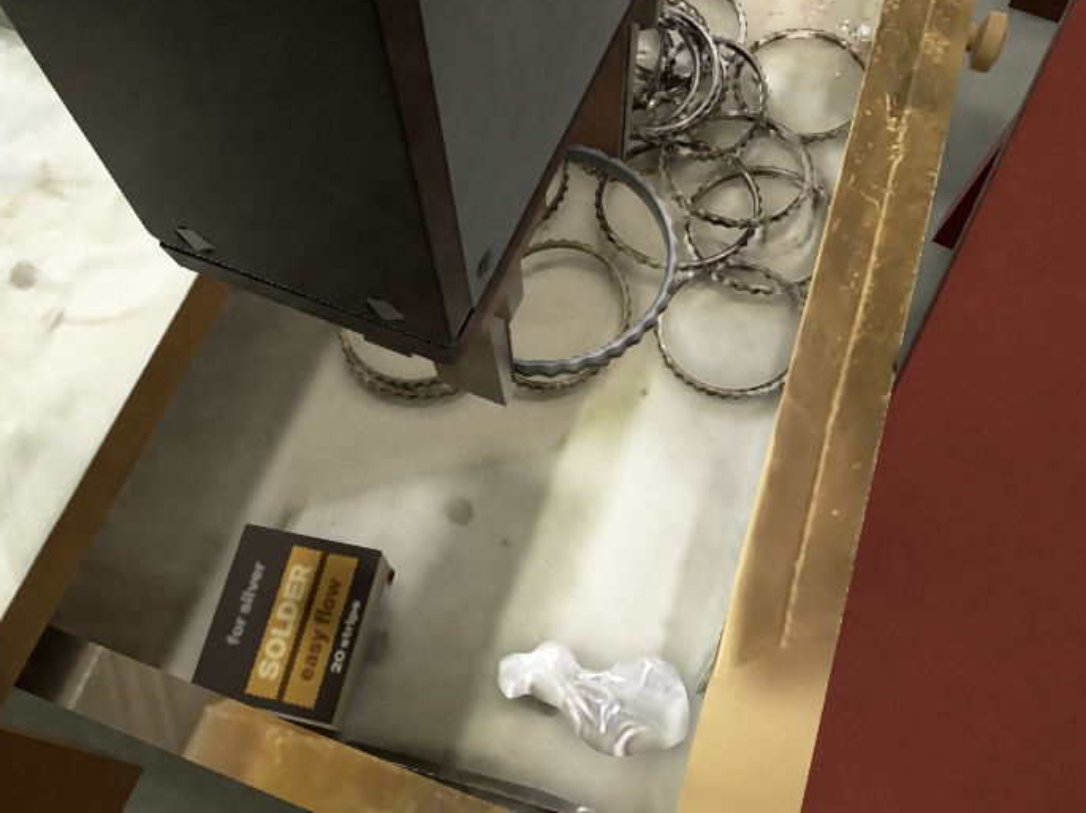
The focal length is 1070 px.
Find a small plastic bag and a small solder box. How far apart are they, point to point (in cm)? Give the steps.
Small plastic bag: at (627, 709), depth ≈ 36.8 cm
Small solder box: at (307, 616), depth ≈ 38.4 cm
Difference across the image ≈ 11.7 cm
Depth difference = 38.4 - 36.8 = 1.6 cm
Straight-line distance = √(difference across the image² + depth difference²) = √(11.7² + 1.6²) = 11.8 cm
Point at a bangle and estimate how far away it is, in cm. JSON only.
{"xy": [619, 247], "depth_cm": 45.7}
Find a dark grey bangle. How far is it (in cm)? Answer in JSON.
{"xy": [638, 189], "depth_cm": 25.4}
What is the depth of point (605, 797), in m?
0.37
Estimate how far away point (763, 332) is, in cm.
44.9
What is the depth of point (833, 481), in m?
0.33
